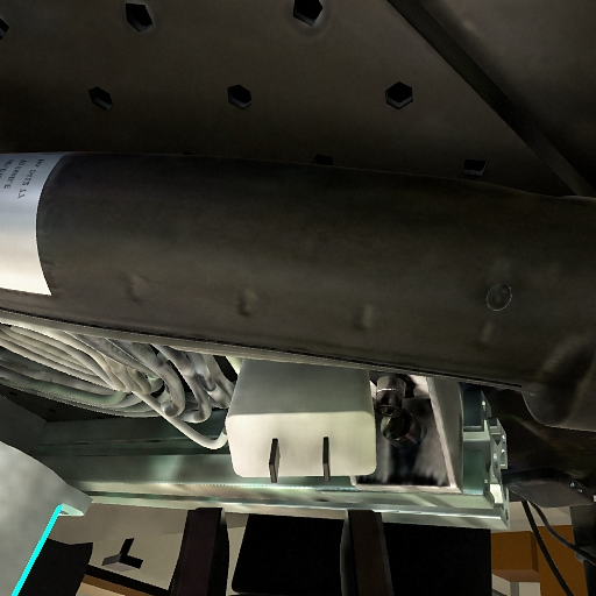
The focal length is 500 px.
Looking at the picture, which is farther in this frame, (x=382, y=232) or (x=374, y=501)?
(x=374, y=501)

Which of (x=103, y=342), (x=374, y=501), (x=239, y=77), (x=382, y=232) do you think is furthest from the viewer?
(x=374, y=501)

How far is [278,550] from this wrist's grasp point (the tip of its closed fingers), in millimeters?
182

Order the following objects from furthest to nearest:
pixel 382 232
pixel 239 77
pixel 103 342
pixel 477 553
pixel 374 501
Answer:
1. pixel 477 553
2. pixel 374 501
3. pixel 103 342
4. pixel 239 77
5. pixel 382 232

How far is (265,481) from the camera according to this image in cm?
21.4

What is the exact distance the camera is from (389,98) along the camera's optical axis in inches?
4.26

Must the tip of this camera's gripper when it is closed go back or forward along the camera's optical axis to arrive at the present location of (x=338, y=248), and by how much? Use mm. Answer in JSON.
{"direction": "back", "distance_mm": 27}

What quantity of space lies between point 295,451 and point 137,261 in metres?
0.063

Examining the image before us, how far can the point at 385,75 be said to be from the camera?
4.00 inches

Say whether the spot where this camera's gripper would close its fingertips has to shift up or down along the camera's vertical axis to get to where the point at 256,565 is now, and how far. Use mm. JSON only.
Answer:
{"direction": "down", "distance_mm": 98}

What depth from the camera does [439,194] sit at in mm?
93

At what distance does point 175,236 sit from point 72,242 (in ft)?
0.064

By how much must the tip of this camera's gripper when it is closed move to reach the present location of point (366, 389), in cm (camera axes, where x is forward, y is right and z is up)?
(1.2, 2.1, 3.1)

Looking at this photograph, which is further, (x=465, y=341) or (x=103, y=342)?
(x=103, y=342)

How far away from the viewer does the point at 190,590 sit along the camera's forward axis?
93 millimetres

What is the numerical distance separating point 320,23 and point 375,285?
52 millimetres

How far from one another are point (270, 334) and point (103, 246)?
36mm

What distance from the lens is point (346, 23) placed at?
95 mm

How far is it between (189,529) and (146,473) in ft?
0.553

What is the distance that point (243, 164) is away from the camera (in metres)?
0.097

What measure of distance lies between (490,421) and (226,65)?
16.9 centimetres

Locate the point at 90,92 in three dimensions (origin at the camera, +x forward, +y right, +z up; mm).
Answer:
(121, -51, 50)

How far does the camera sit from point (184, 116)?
0.393 ft

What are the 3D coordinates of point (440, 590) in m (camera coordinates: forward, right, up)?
(0.242, 0.070, -0.143)

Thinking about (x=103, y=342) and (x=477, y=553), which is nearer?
(x=103, y=342)

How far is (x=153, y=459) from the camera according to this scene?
260 millimetres

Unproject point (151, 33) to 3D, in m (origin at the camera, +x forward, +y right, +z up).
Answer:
(0.105, -0.031, 0.056)
